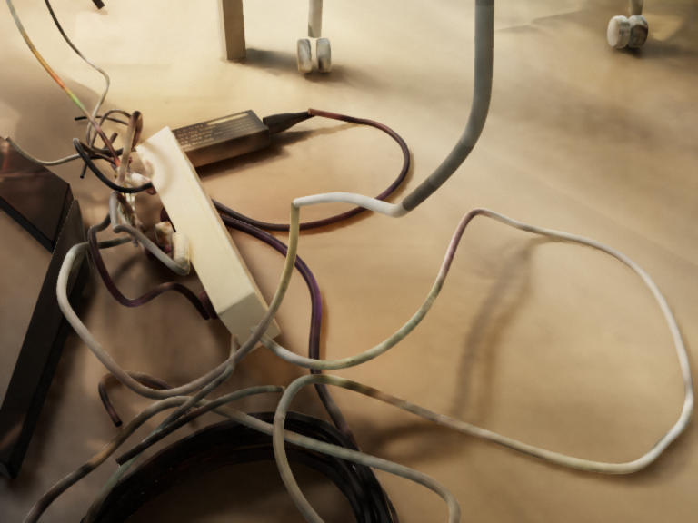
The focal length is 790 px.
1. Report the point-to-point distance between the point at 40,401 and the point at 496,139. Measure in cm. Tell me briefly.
approx 66.0 cm
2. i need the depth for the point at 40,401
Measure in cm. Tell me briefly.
Close to 71.3 cm.
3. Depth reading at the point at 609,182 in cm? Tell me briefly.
The camera is 99.6 cm from the point at 609,182.
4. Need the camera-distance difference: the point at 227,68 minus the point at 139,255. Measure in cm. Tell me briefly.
The point at 227,68 is farther by 32.1 cm.
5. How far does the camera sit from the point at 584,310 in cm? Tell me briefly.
82.6 cm.
